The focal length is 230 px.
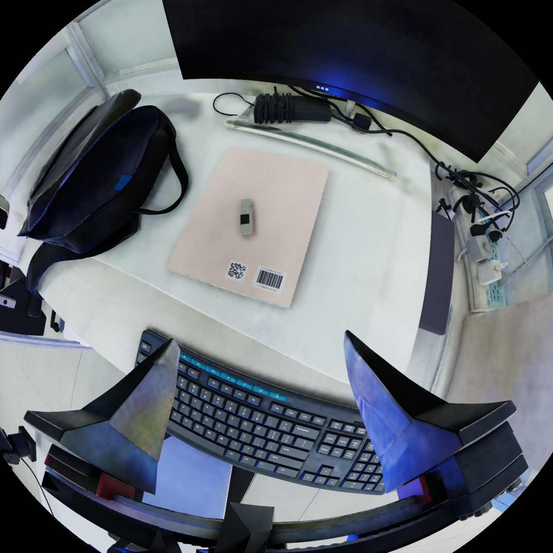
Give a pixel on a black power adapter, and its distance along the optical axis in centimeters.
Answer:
[271,105], 31.3 centimeters

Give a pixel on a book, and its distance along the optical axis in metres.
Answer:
(264, 273), 0.255 metres

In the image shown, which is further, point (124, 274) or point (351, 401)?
point (124, 274)

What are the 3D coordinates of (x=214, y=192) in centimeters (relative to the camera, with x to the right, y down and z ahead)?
(-8.5, -11.6, 28.8)

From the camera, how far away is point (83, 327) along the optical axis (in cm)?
31.2

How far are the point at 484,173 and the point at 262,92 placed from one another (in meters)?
0.524

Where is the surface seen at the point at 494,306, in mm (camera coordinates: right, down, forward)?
(403, 56, 277)

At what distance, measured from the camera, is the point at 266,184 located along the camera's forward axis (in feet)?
0.946

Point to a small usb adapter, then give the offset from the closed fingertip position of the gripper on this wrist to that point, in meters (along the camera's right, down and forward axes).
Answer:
[245, 220], offset (-0.029, -0.102, 0.158)

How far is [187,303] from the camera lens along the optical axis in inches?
10.44

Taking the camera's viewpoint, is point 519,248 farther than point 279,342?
Yes

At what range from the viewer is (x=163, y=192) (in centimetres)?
31.3

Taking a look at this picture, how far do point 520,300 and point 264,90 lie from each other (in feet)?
2.249

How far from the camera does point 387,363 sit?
7.8 centimetres

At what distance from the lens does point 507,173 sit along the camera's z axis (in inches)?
10.36

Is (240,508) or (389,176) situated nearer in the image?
(240,508)

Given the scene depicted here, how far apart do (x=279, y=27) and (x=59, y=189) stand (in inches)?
21.26

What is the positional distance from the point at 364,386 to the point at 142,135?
1.686 ft

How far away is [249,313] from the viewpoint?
0.853ft

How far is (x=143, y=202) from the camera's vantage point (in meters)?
0.273
